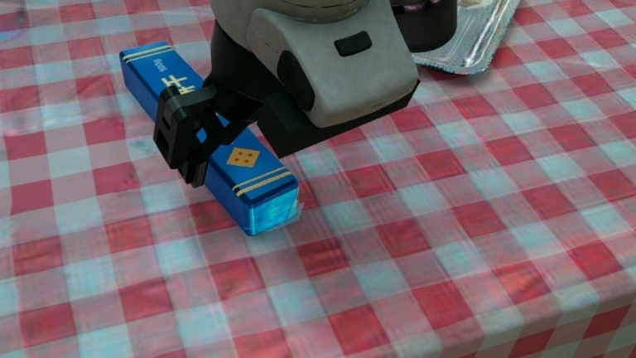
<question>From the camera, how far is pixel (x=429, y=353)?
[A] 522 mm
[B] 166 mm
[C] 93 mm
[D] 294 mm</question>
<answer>[A]</answer>
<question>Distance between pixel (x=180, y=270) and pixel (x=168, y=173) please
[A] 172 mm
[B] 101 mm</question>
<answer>[B]</answer>
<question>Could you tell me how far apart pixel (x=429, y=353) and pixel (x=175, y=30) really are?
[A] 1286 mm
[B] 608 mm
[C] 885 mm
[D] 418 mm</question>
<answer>[D]</answer>
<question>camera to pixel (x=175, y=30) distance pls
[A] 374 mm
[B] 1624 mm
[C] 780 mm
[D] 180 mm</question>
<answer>[C]</answer>
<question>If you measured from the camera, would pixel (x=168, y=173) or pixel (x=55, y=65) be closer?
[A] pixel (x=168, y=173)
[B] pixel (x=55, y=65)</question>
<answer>[A]</answer>
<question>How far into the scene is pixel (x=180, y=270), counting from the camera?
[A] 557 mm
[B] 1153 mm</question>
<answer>[A]</answer>
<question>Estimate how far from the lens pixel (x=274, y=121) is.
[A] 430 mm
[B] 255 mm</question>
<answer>[A]</answer>
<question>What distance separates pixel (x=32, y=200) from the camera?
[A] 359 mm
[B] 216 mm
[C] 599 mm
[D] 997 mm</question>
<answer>[C]</answer>
